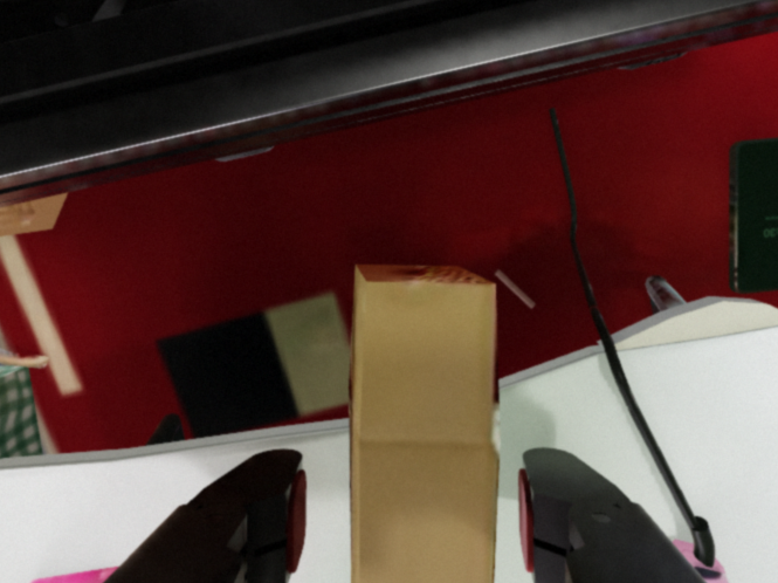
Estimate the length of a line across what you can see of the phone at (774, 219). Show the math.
True size ≈ 14.4 cm
Endpoints: (774, 138), (774, 290)
Apparent size = 290 - 138 = 152 px
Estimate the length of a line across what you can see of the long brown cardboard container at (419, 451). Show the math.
True size ≈ 6.8 cm
Endpoints: (350, 451), (499, 451)
Apparent size = 499 - 350 = 149 px
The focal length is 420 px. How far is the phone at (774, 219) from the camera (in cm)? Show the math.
Distance from the camera = focal length · true size / apparent size = 420 · 14.4 / 152 = 39.8 cm
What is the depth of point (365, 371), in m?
0.169
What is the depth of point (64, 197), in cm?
41.1
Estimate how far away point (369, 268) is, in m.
0.194
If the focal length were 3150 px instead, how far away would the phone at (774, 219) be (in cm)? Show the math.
Distance from the camera = focal length · true size / apparent size = 3150 · 14.4 / 152 = 298.4 cm
